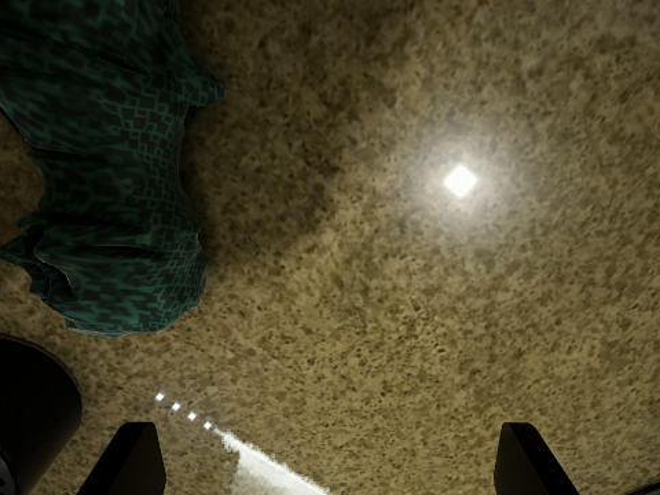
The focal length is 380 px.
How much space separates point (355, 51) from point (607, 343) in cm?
22.5

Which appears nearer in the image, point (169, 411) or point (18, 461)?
point (18, 461)

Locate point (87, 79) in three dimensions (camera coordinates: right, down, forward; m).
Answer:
(-0.083, -0.057, 0.130)

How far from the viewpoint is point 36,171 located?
193 millimetres

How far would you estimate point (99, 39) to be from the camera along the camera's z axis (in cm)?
13.1

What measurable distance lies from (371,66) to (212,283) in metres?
0.141

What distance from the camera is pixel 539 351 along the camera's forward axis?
0.777ft

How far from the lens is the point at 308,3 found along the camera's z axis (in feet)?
0.554

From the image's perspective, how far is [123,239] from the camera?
0.150m

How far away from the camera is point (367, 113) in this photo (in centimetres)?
18.6

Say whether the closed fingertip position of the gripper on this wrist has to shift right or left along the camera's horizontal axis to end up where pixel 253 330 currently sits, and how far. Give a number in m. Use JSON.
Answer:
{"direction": "left", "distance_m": 0.045}

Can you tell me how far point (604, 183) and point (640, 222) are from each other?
33mm

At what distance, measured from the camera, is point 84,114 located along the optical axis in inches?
5.32

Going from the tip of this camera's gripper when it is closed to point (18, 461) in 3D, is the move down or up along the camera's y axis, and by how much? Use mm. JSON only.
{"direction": "down", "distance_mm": 60}

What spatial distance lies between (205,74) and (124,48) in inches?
1.29

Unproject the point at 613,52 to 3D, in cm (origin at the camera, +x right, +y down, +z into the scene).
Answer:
(13.2, -9.0, 17.8)

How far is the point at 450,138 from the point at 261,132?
9.3 cm

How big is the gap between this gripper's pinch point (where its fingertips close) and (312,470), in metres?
0.198

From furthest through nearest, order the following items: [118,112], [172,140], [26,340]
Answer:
[26,340] > [172,140] > [118,112]

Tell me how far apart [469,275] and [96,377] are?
23.5 cm

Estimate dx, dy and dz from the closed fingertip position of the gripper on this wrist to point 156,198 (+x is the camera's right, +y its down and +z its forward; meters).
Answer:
(-0.074, -0.067, 0.057)

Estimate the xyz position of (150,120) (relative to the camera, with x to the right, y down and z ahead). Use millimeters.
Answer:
(-71, -50, 151)

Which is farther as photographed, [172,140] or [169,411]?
[169,411]

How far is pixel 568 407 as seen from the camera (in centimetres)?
25.3

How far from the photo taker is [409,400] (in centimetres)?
24.9

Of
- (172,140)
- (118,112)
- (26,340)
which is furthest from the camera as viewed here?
(26,340)

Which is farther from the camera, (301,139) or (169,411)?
(169,411)
